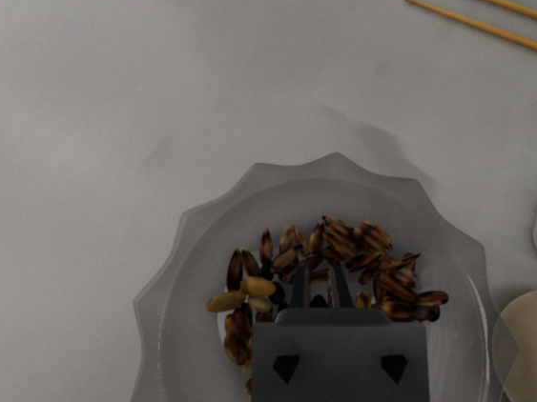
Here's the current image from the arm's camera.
Q1. Is the wooden chopstick located at x=494, y=0 rightward of where the gripper currently is?
A1. Yep

Q2. How far ahead of the fingertips is the wooden chopstick located at x=494, y=0, measured along the gripper's pointing direction (inches)? A rough figure will do.
A2. 8 inches

Q3. up or down in the cam view to aim at the wooden chopstick located at x=494, y=0
A3. Up

